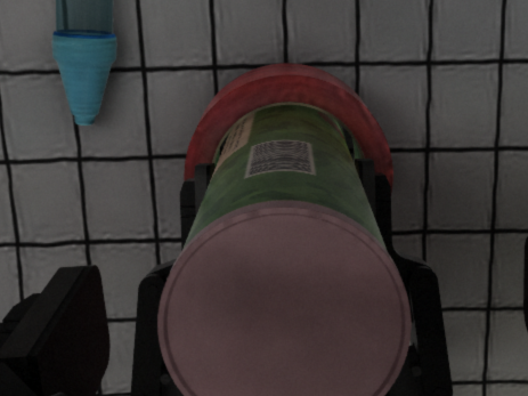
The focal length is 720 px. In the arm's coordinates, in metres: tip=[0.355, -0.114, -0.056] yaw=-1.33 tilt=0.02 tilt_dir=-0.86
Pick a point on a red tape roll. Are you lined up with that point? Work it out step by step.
Red tape roll: pixel (277, 88)
Going straight down, the gripper lands at: (306, 232)
Gap right in the picture ≈ -0.006 m
Gap up in the picture ≈ 0.011 m
Picture right, in the arm's axes = (cos(yaw), sin(yaw)) = (cos(-1.33), sin(-1.33)) = (0.238, -0.971)
Picture up, in the arm's axes = (-sin(yaw), cos(yaw)) = (0.971, 0.238)
Move = gap right × picture right + gap up × picture up = -0.006 × (0.238, -0.971) + 0.011 × (0.971, 0.238) = (0.009, 0.008) m
New position = tip + move = (0.355, -0.114) + (0.009, 0.008) = (0.364, -0.106) m
Length of the move = √(0.009² + 0.008²) = 0.012 m
Lined up (within 0.02 m)? 0.012 < 0.02, so yes
